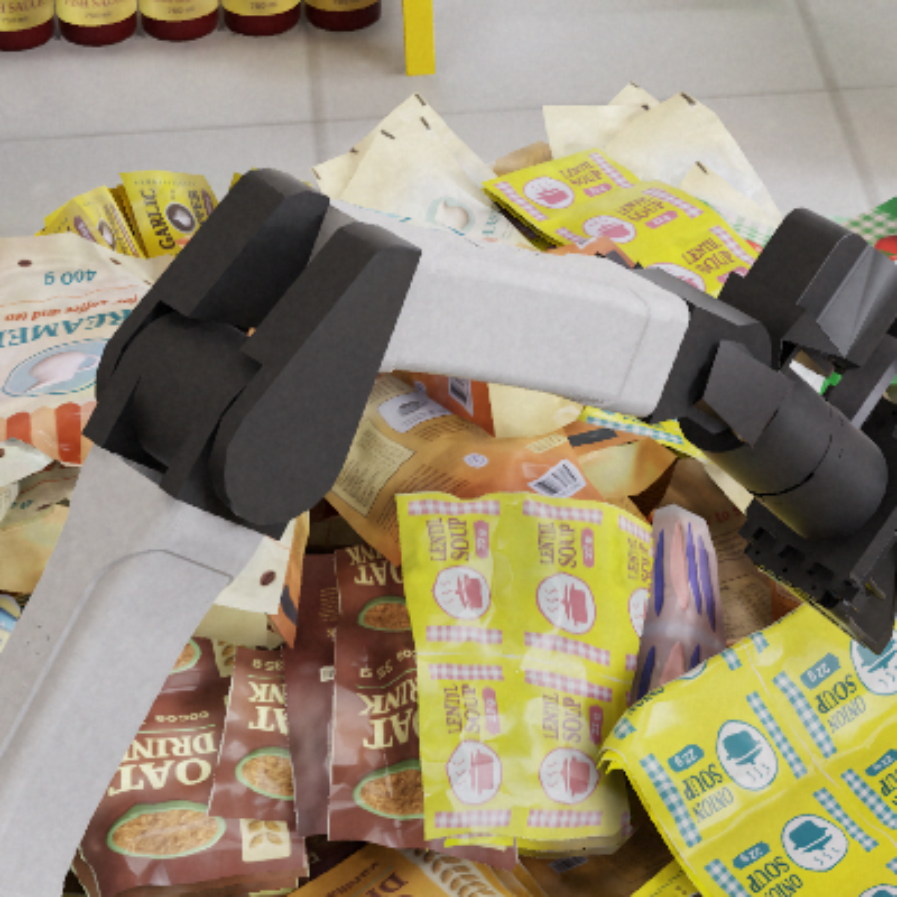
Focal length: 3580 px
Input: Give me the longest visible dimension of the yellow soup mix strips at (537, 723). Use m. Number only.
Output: 0.19
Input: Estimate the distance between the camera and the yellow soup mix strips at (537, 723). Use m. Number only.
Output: 1.85
